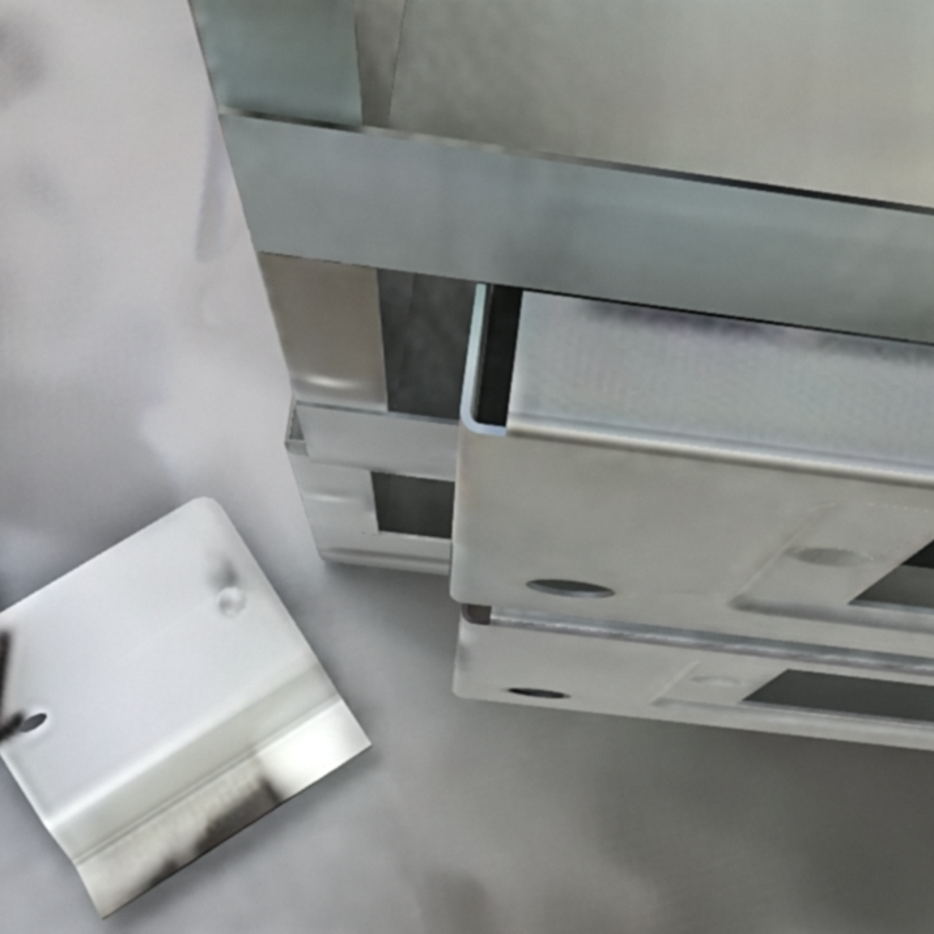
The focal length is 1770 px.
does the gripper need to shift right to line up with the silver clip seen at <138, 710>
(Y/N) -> N
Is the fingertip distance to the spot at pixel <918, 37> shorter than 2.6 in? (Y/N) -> N
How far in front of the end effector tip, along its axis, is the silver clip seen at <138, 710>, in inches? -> 7.4 in
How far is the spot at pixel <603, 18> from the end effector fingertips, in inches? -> 4.8 in
